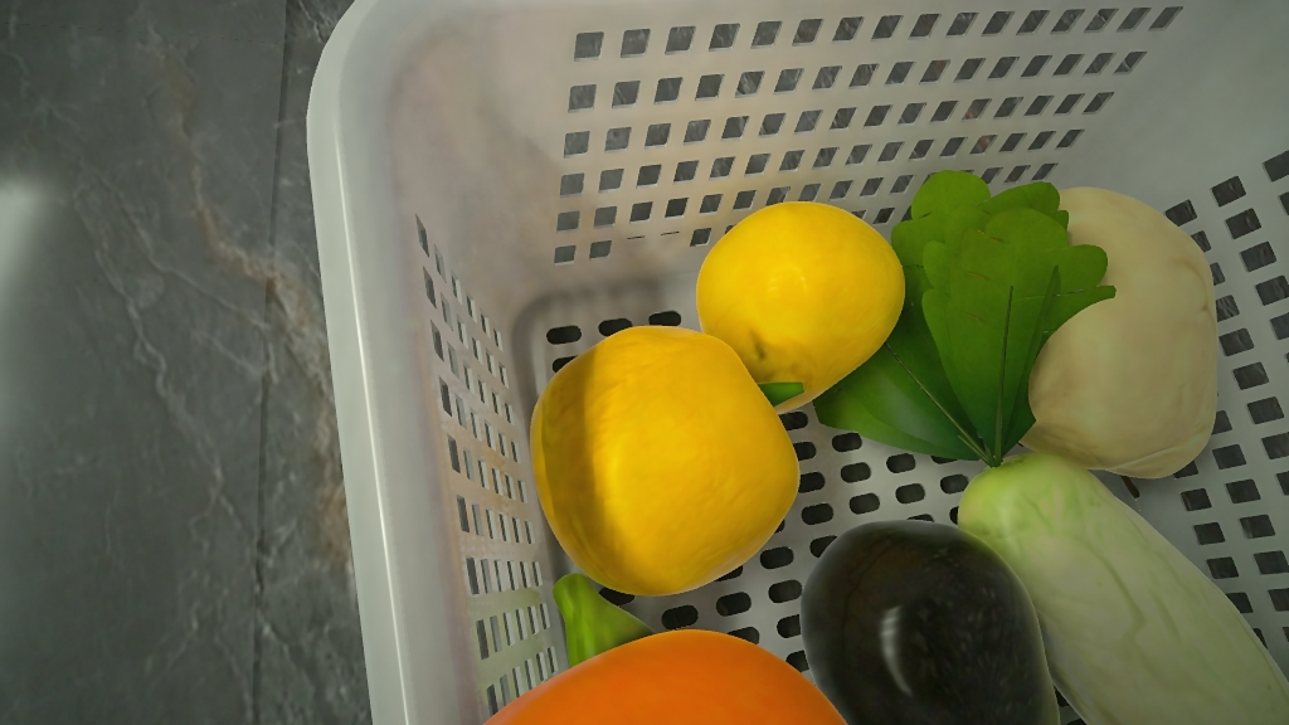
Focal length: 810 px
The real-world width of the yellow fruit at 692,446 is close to 6.2 centimetres.
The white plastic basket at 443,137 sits 16.6 centimetres from the camera.
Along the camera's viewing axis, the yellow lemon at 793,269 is 20.3 centimetres out.
